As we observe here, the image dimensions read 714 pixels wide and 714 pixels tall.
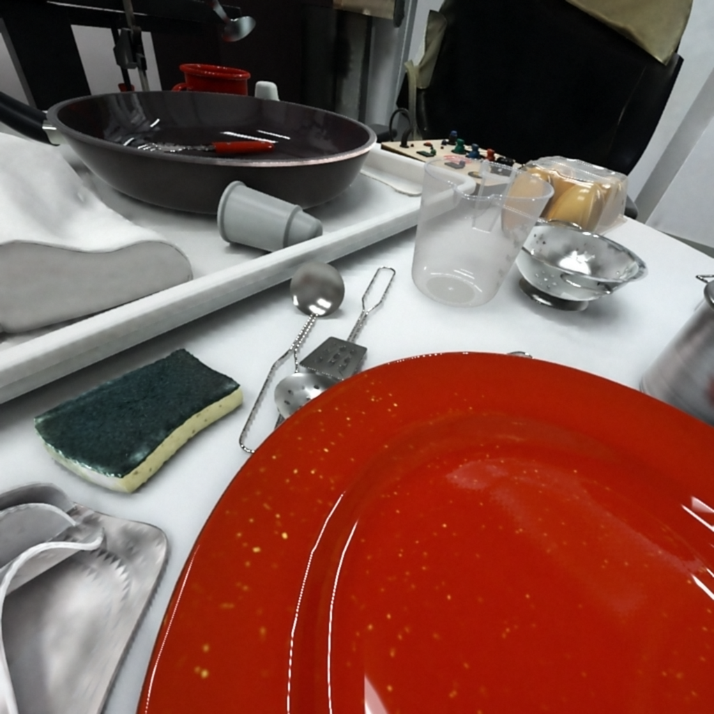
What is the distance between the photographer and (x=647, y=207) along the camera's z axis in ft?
3.831

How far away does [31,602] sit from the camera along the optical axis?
115mm

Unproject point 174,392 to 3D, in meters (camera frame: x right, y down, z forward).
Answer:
(-0.082, 0.016, 0.168)

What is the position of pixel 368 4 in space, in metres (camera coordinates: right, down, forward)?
(0.039, -1.203, 1.266)

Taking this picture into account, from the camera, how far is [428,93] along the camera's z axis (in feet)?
3.490

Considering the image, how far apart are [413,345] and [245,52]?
1425 millimetres

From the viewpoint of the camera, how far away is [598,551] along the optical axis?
0.481 ft

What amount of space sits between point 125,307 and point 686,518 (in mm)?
274

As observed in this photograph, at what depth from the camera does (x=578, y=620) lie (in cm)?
12.7

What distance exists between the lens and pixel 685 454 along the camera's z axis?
6.74 inches

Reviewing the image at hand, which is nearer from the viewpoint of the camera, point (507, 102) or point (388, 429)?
point (388, 429)

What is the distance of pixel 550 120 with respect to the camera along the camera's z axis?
37.42 inches

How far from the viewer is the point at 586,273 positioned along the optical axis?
12.41 inches

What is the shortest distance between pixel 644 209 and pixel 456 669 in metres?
1.488

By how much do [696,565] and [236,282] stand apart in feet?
0.832

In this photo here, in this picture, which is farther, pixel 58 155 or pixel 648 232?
pixel 648 232

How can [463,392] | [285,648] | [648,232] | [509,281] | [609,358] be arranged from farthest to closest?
[648,232] → [509,281] → [609,358] → [463,392] → [285,648]
